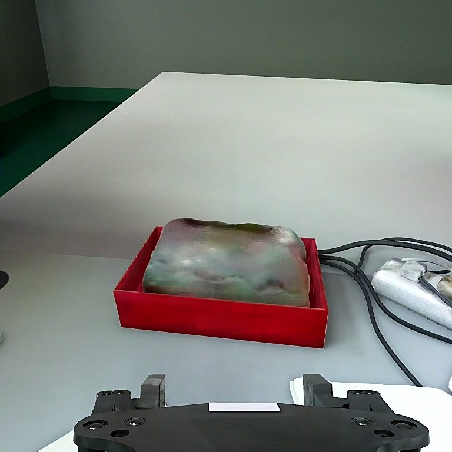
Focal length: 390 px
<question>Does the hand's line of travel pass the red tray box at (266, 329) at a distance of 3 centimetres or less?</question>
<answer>no</answer>
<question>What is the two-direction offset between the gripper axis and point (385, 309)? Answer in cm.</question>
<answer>right: 18.5 centimetres, then up: 1.6 centimetres</answer>
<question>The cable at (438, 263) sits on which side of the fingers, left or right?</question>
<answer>right</answer>
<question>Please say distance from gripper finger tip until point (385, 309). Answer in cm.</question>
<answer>33.1 centimetres</answer>
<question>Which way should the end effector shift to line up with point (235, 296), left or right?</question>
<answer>right</answer>
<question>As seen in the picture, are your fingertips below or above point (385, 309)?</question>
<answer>below</answer>
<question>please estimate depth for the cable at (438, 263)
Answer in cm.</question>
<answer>44.3 centimetres</answer>
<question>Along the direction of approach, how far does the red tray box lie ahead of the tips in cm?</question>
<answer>23.0 centimetres</answer>
